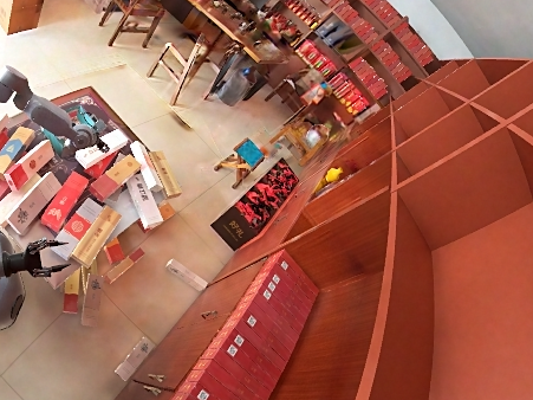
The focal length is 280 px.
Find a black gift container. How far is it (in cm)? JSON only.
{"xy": [262, 206], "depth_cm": 203.7}
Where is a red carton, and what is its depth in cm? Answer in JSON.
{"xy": [195, 375], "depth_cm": 82.4}
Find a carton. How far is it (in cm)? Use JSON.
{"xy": [92, 316], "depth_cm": 129.5}
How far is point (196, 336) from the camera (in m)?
1.156
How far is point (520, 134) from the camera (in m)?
0.445
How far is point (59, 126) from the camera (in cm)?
73.1
